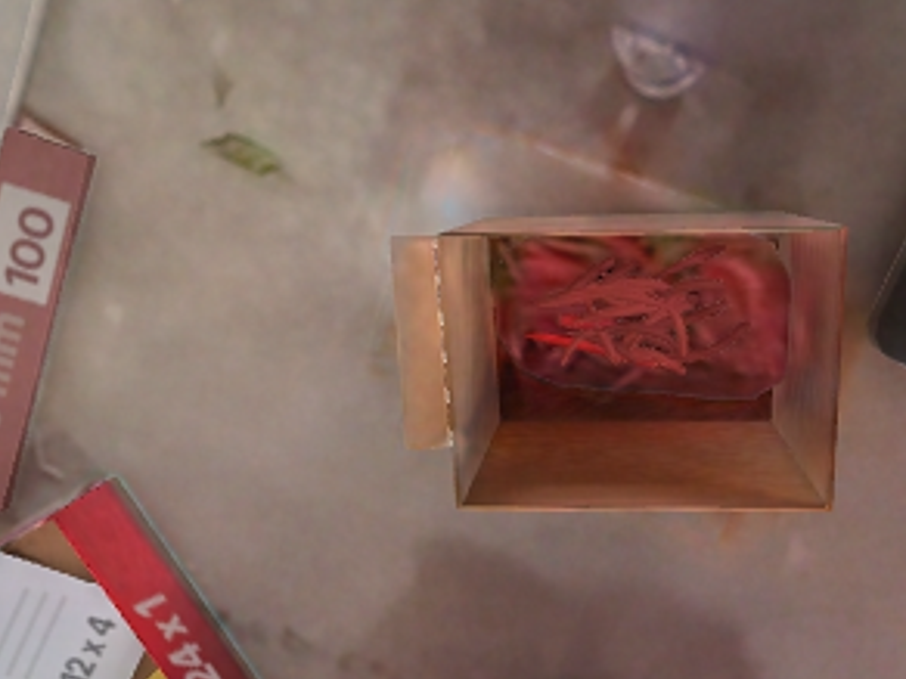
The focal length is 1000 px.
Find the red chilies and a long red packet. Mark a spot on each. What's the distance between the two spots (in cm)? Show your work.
Red chilies: pixel (693, 327), depth ≈ 76.4 cm
Long red packet: pixel (20, 286), depth ≈ 85.1 cm
Offset in the image plane ≈ 56.2 cm
Depth offset = 85.1 - 76.4 = 8.7 cm
Distance = √(offset in the image plane² + depth offset²) = √(56.2² + 8.7²) = 56.9 cm
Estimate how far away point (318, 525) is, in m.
0.911
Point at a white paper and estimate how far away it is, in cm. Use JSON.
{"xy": [38, 627], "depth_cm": 91.8}
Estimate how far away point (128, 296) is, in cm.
86.4
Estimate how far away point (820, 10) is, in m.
0.778
